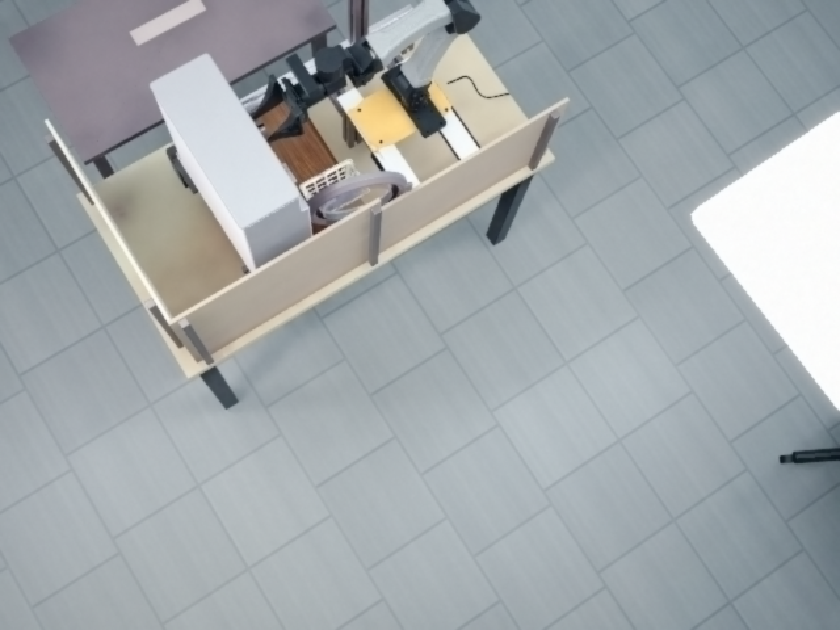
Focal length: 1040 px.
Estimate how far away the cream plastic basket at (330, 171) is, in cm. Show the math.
Actual size: about 15.0 cm
Edge pixels: (302, 192), (355, 165)
Apparent size = sqrt((355 - 302)^2 + (192 - 165)^2) = 59 px
Depth = focal length * actual size / apparent size = 1040 * 15.0 / 59 = 264.4 cm
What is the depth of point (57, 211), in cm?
348.8
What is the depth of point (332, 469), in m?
3.34
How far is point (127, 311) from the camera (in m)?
3.42
